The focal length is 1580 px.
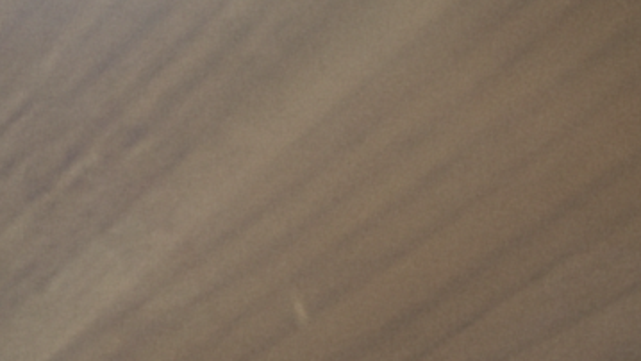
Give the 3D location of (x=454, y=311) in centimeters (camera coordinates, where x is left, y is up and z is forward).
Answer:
(-1.9, -1.9, 22.8)

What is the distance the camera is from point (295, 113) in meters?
0.20

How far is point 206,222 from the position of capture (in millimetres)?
218

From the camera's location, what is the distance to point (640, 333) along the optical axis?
229mm

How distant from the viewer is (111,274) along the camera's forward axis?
0.744 ft

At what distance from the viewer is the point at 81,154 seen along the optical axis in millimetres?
211

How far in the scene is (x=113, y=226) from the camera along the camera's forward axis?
8.65 inches

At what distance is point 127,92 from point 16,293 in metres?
0.04

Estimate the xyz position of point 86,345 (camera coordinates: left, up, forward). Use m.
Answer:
(0.035, -0.025, 0.238)

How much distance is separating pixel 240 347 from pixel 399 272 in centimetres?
2.9

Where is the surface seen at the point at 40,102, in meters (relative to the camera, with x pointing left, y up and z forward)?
(0.036, 0.010, 0.205)

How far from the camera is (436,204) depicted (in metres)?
0.21

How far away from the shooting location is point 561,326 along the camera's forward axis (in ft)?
0.75

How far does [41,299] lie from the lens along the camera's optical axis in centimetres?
23.1
